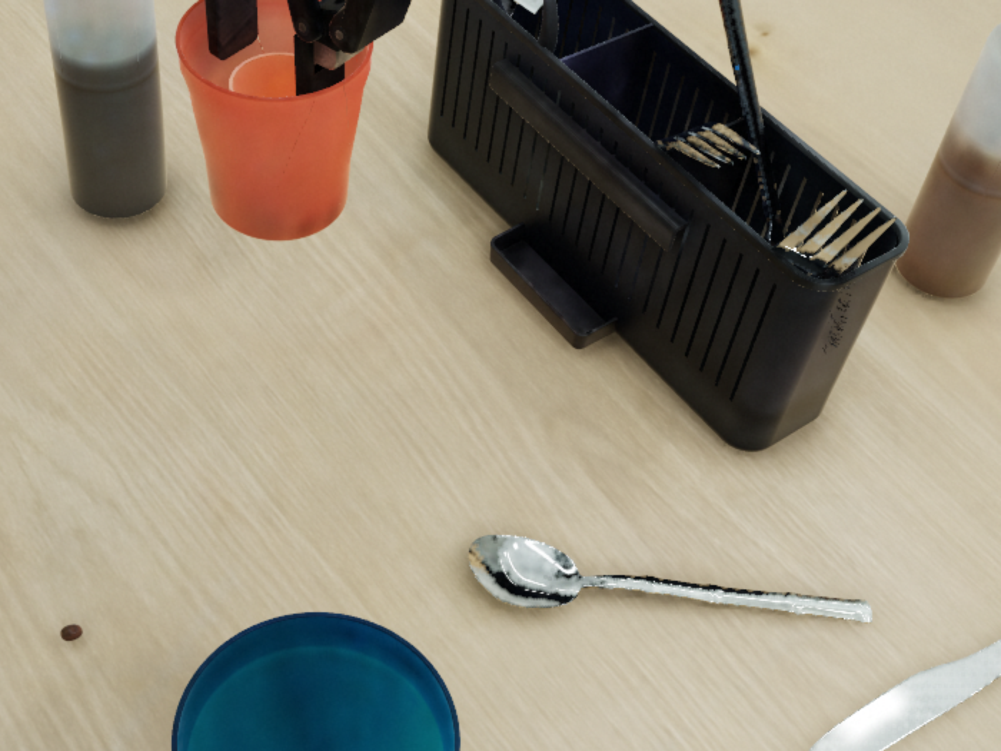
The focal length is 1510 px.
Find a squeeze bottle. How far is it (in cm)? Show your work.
Pixel: (92, 46)
Opposite edges: (60, 111), (162, 102)
Apparent size = √((162 - 60)² + (111 - 102)²) = 102 px
Real size ≈ 4.7 cm
Depth = focal length · real size / apparent size = 1510 · 4.7 / 102 = 69.6 cm
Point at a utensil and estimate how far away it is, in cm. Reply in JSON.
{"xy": [768, 198], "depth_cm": 65.6}
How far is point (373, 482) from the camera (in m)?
0.655
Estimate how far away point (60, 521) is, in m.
0.632
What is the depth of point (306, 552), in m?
0.630
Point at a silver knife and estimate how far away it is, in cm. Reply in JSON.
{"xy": [914, 705], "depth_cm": 60.1}
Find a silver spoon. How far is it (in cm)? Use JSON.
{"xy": [508, 578], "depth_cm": 62.5}
